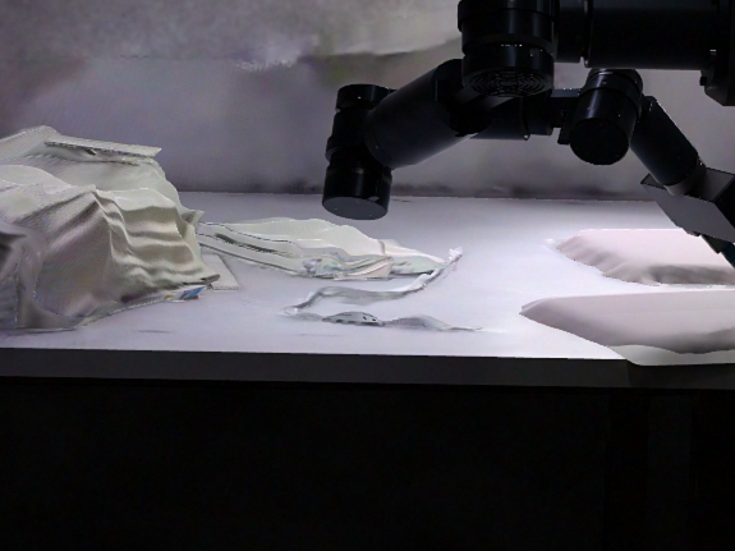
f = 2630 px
Could you work out the distance between the long white strip at (440,272) and the white cloth at (606,321)?

approx 1.4 ft

Which is the closer of the two, point (53,196) or point (476,542)?

That would be point (53,196).

Tell me the distance between the camera and the white cloth at (606,321).

That's 10.0 ft.

What's the range from the camera to the long white strip at (440,272)?

Estimated at 11.2 ft.

